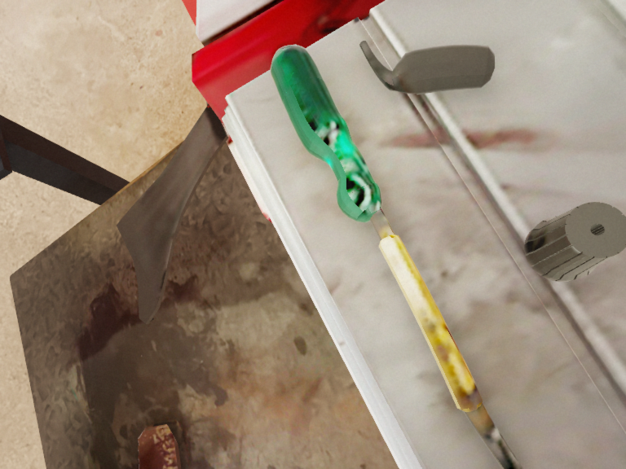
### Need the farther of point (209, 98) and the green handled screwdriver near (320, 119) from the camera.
Point (209, 98).

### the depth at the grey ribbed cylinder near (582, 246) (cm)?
16.9 centimeters.

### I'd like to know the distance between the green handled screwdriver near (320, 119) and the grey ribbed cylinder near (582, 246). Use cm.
14.4 centimeters.

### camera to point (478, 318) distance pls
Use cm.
21.9 centimeters.

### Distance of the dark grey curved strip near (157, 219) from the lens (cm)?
32.5 centimeters.

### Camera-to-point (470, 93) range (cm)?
24.8 centimeters.

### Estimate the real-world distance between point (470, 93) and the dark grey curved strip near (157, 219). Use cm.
24.7 centimeters.

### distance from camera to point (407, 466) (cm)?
22.6 centimeters.

